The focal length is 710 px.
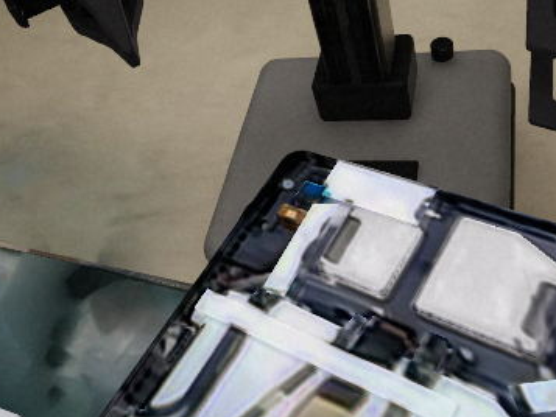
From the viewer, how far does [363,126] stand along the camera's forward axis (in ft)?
3.884

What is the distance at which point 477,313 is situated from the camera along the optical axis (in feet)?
0.742

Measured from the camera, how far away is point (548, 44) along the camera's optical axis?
0.861 ft

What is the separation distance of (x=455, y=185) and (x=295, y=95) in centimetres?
36.1

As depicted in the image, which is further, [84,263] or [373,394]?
[84,263]

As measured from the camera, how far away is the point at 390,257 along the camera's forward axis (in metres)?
0.247

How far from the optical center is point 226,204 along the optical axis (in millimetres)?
1155

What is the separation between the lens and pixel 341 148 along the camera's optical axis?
3.825 ft

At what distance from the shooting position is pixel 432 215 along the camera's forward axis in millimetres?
255

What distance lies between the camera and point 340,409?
0.218 m

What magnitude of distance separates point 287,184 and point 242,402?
91 mm

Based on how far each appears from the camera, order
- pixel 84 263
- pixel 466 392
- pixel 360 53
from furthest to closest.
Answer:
pixel 360 53 > pixel 84 263 > pixel 466 392

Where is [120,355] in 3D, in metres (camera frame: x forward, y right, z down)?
(0.387, -0.084, 0.079)

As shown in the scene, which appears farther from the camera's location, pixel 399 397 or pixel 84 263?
pixel 84 263

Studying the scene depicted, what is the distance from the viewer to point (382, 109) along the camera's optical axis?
115.8 cm

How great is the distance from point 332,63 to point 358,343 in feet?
2.991

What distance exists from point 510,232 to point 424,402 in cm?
6.8

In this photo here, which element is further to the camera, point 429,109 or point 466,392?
point 429,109

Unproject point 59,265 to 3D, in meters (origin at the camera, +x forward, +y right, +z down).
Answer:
(0.437, -0.133, 0.034)

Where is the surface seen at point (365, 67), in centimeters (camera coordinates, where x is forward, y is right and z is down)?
(111.1, 13.9, -22.4)

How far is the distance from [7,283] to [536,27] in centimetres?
33.6

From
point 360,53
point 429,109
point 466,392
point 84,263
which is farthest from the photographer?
point 429,109

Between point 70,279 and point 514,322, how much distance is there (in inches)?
11.28
